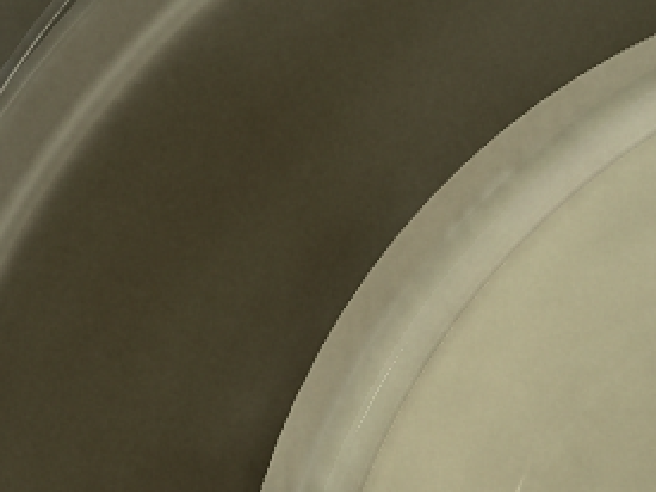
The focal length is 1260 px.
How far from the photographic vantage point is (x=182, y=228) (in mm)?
133

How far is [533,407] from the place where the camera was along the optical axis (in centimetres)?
13.9

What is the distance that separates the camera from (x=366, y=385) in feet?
0.309

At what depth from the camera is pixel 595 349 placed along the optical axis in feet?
0.461

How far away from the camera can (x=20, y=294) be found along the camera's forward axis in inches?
4.31

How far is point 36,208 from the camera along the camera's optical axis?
106 millimetres

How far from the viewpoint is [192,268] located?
0.139m

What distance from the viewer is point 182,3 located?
0.106 m

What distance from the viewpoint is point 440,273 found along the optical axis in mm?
95

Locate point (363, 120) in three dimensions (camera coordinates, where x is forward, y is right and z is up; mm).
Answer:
(144, 4, 14)
